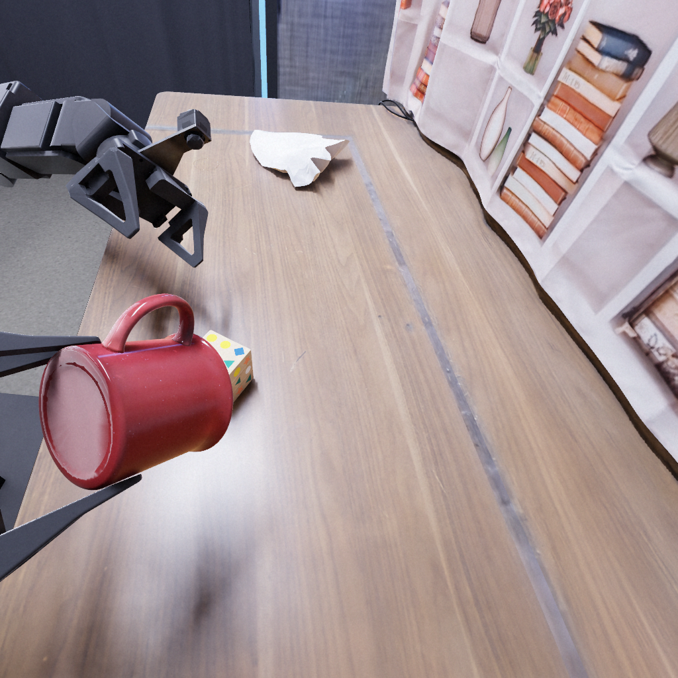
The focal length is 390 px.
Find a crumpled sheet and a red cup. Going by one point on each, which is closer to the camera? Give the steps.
Crumpled sheet: at (292, 147), depth ≈ 81.8 cm
Red cup: at (107, 388), depth ≈ 20.2 cm
Compare the depths: 20.2 < 81.8
Closer to the camera: red cup
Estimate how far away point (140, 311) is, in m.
0.227
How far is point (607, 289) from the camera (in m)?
0.528
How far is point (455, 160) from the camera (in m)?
0.940
